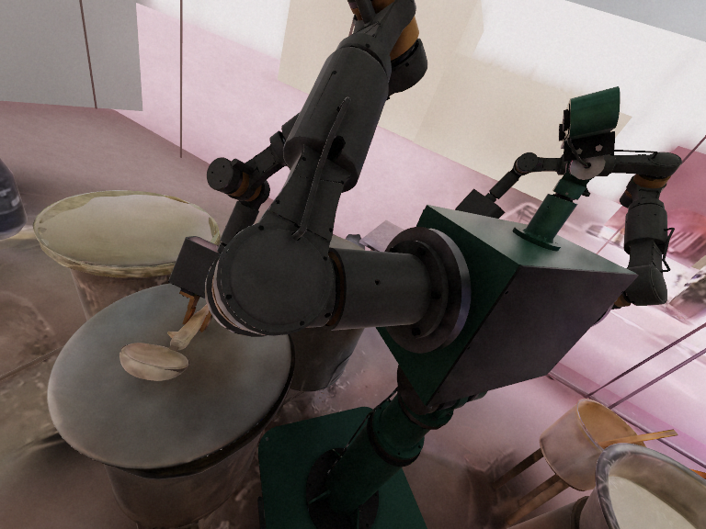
the wooden paddle located at (604, 444) z distance from camera: 108.0 cm.
dist the wooden paddle located at (604, 444) to the ladle located at (159, 367): 153.4 cm.
camera range to the ladle located at (159, 367): 39.1 cm.
distance camera to the spot at pixel (578, 455): 100.3 cm.
depth reading for the brown stand located at (553, 489): 110.6 cm.
the spot at pixel (316, 467) distance from lens: 94.3 cm.
the spot at pixel (506, 229) z distance from camera: 43.5 cm.
farther target (the spot at pixel (168, 481), the spot at pixel (446, 260)): The spot at pixel (168, 481).
